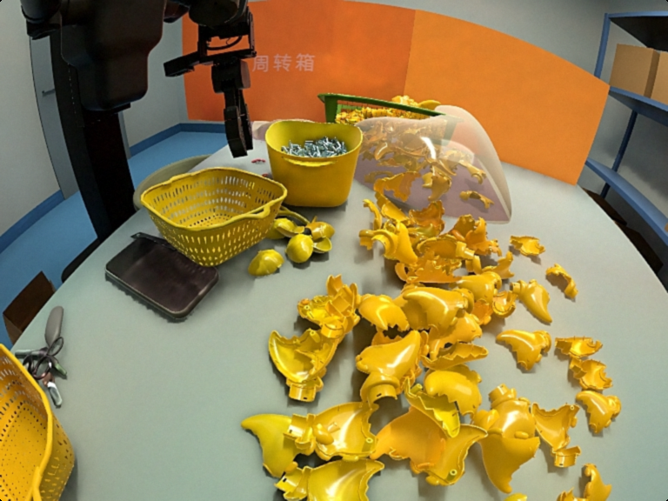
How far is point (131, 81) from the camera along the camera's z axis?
533 mm

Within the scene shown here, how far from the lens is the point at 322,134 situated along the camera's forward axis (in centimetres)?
56.4

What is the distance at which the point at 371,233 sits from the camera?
1.189 ft

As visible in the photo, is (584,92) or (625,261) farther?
(584,92)

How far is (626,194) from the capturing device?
0.979 meters

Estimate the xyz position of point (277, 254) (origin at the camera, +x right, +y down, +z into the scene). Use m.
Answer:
(-0.070, 0.005, 0.352)

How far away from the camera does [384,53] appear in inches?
27.27

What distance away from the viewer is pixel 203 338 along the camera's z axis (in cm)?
26.1

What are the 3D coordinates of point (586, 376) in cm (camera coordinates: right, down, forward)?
(31.2, 15.5, 23.2)

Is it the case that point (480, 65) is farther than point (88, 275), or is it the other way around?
point (480, 65)

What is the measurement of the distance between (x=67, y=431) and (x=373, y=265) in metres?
0.405

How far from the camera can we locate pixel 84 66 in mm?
421

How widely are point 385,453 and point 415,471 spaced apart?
30 mm

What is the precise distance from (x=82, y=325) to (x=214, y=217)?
0.255 m

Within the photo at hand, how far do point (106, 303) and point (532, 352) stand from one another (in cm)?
49.9

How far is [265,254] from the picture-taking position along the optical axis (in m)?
0.344

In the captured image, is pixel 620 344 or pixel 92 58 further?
pixel 92 58
